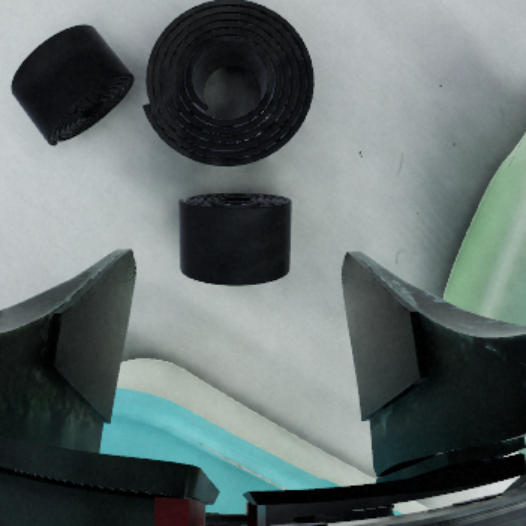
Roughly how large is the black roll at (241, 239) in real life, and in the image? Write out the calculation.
Real size: about 6.2 cm
Endpoints: (179, 239), (290, 239)
Apparent size = 290 - 179 = 111 px
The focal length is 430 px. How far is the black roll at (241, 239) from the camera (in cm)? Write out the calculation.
Distance = focal length * real size / apparent size = 430 * 6.2 / 111 = 24.0 cm
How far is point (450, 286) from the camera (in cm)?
26.8
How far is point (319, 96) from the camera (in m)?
0.267
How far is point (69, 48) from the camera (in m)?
0.209
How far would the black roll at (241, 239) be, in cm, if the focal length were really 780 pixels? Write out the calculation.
Distance = focal length * real size / apparent size = 780 * 6.2 / 111 = 43.6 cm
